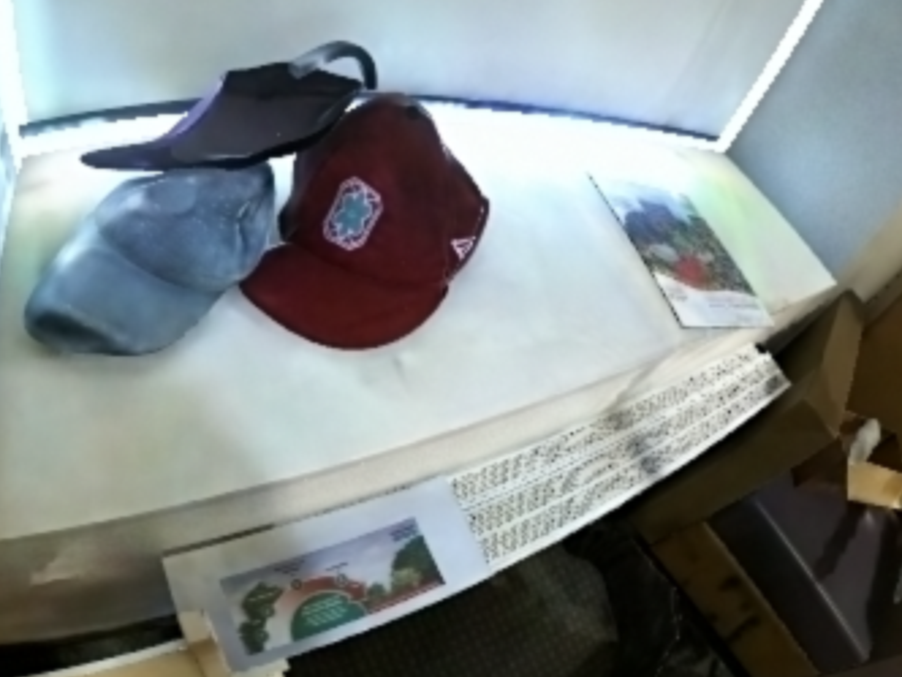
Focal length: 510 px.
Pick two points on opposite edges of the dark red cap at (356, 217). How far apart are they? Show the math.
Real span ≈ 17.8 cm
Opposite edges: (291, 175), (452, 279)
Apparent span = sqrt((452 - 291)^2 + (279 - 175)^2) = 192 px
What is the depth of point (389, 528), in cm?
48.2
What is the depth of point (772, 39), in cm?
70.0
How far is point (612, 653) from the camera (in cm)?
100.0
